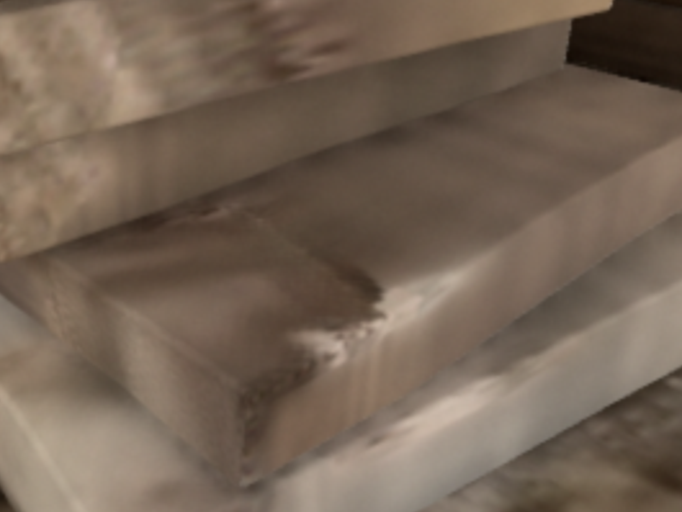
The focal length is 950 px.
- Measure how far the spot at pixel 503,122 and the wooden shingle at 75,472 are from each other. Answer in cm.
- About 7.3 centimeters apart.
- Measure how far the spot at pixel 276,75 and the spot at pixel 104,382 are from each other. Answer in cm.
- About 3.7 centimeters apart.
- Measure how far the spot at pixel 611,237 and the spot at pixel 135,389 are from each other. Answer in cm.
- About 6.2 centimeters apart.
